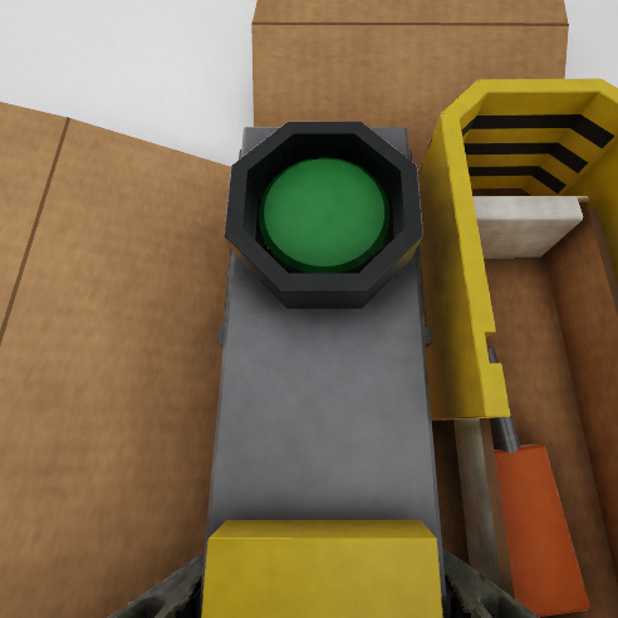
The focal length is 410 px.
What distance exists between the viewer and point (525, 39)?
0.453ft

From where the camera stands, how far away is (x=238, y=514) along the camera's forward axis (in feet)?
0.30

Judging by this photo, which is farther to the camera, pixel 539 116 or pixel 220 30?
pixel 220 30

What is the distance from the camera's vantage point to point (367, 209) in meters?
0.10

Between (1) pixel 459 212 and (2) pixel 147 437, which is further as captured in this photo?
(2) pixel 147 437

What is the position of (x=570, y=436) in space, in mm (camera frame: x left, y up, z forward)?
(-79, -37, 125)

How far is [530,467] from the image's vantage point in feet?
0.38

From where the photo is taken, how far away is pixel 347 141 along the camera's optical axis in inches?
3.83

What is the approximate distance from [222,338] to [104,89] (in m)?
0.14

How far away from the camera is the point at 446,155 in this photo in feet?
0.32

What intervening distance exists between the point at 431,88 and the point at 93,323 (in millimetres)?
142

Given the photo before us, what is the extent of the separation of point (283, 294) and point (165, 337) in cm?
5.8

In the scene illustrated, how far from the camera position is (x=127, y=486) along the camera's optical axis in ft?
0.39

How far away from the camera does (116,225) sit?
13.0 cm

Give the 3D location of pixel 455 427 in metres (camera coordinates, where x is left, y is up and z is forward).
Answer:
(-0.045, -0.035, 0.127)

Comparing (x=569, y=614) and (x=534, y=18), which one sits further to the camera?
(x=534, y=18)

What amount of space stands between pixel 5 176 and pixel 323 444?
11.7 cm
